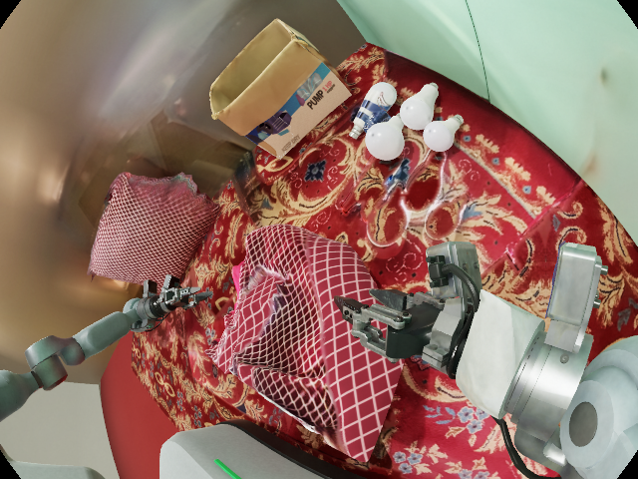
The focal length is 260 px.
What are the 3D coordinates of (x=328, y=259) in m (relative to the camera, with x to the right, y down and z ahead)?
(0.017, 0.036, 0.467)

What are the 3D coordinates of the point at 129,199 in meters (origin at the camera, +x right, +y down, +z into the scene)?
(-0.595, -0.126, 0.670)

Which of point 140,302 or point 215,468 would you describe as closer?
point 215,468

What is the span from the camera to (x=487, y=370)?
0.123 m

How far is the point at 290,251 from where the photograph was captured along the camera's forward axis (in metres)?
0.491

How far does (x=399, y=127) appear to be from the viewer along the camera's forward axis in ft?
1.617

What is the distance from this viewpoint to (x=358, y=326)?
0.225m

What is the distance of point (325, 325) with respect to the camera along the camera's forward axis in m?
0.383

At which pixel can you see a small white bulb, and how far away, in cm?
[440,141], 42.2 cm

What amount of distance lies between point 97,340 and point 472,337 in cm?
77.6

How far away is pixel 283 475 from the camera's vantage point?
31.9 cm

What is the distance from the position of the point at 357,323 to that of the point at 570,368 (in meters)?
0.175

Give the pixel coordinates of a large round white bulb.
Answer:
[389, 148]

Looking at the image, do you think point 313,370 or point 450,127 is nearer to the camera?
point 313,370

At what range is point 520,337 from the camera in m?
0.114

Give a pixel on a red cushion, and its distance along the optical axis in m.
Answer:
(152, 230), 0.743 m

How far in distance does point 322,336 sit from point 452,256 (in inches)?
9.86

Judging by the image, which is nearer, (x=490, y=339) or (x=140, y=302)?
(x=490, y=339)

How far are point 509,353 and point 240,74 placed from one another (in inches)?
32.07

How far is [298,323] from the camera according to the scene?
41.8 centimetres

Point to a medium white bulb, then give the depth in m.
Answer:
(421,106), 0.444 m

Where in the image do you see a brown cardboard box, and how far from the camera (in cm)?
(249, 89), 49.6 cm
